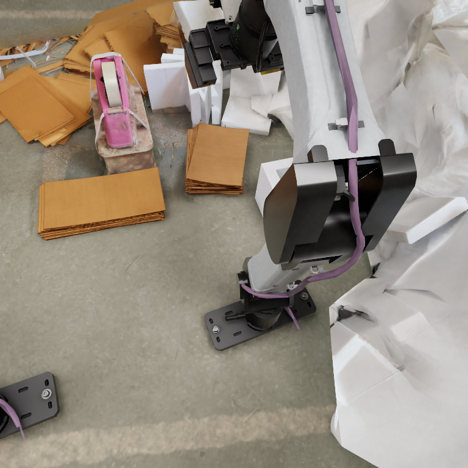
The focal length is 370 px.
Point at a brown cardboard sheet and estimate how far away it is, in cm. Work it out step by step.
Pixel: (220, 144)
Edges: (193, 151), (245, 158)
Apparent span = sqrt((245 - 193)**2 + (158 - 151)**2) = 52 px
True span ~ 12.0 cm
Distance = focal length * true span / apparent span = 370 * 12.0 / 52 = 85.4 cm
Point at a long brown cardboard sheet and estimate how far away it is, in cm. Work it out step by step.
Pixel: (58, 208)
Edges: (43, 206), (161, 190)
Apparent span = sqrt((161 - 43)**2 + (206 - 190)**2) = 119 px
True span ~ 24.1 cm
Distance = focal length * true span / apparent span = 370 * 24.1 / 119 = 74.9 cm
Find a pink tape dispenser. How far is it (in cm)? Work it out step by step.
Pixel: (113, 134)
Edges: (93, 116), (144, 107)
Apparent span = sqrt((144 - 93)**2 + (116 - 107)**2) = 52 px
True span ~ 11.5 cm
Distance = focal length * true span / apparent span = 370 * 11.5 / 52 = 81.8 cm
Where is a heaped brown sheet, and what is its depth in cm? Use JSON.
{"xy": [70, 107], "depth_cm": 94.8}
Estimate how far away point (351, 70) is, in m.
0.28
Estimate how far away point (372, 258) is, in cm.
73.9
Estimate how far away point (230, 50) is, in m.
0.47
